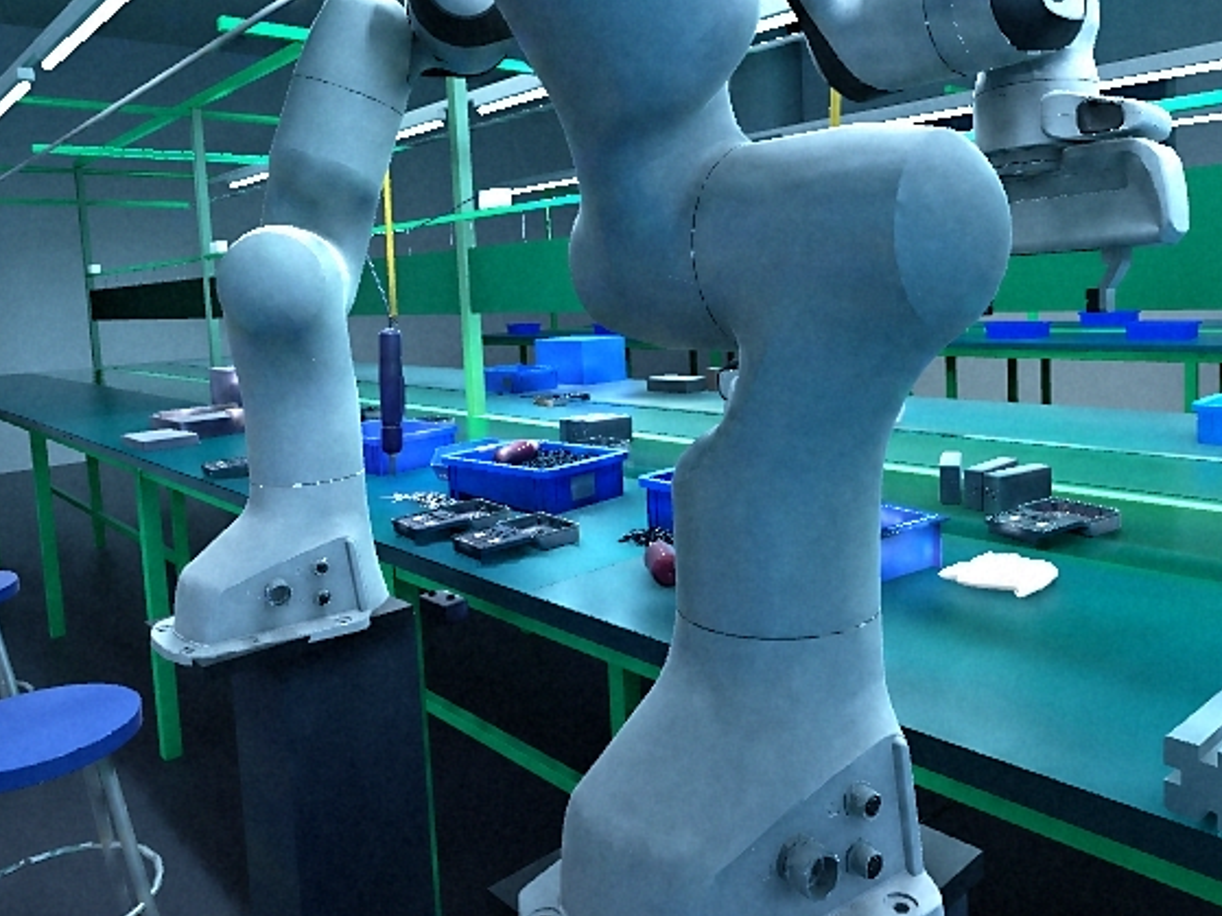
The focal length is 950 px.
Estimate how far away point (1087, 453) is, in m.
1.617
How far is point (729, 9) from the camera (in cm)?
39.9
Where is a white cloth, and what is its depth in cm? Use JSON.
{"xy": [1030, 576], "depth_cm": 94.3}
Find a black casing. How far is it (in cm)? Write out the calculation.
Location: (1035, 527)
Edges: (988, 527), (1121, 512)
Span in pixels = sqrt((1121 - 988)**2 + (527 - 512)**2) = 134 px
Actual span ~ 15.8 cm
Distance = focal length * actual span / span in pixels = 950 * 15.8 / 134 = 112.0 cm
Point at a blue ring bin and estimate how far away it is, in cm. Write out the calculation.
Location: (593, 484)
Edges: (448, 478), (623, 478)
Span in pixels = 623 - 448 = 175 px
Actual span ~ 27.5 cm
Distance = focal length * actual span / span in pixels = 950 * 27.5 / 175 = 149.3 cm
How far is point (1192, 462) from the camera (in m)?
1.508
